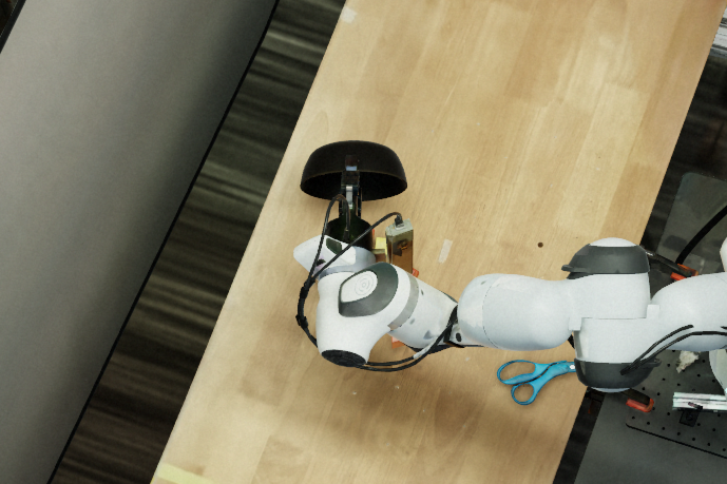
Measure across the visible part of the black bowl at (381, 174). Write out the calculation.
Physical span ≈ 16.1 cm
Edge pixels: (302, 170), (403, 170)
Span in the image = 403 - 302 = 101 px
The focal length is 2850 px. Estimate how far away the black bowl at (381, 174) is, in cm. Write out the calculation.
Depth = focal length * physical span / span in the image = 2850 * 16.1 / 101 = 454.3 cm
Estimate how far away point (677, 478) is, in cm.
457.6
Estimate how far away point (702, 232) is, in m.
4.668
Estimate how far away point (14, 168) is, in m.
4.286
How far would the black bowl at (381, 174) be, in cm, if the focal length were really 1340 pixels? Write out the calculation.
Depth = focal length * physical span / span in the image = 1340 * 16.1 / 101 = 213.6 cm
